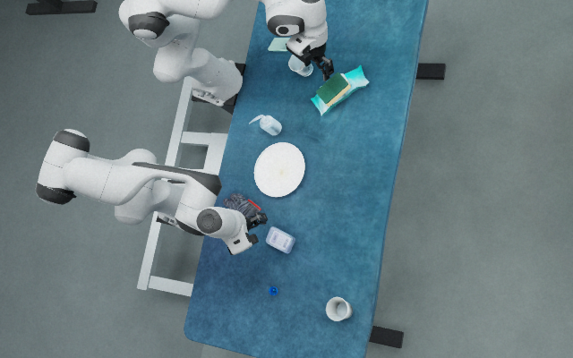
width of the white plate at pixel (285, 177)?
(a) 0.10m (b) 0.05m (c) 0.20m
c

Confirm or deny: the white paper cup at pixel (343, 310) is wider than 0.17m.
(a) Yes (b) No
b

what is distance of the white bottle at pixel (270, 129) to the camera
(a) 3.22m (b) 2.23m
b

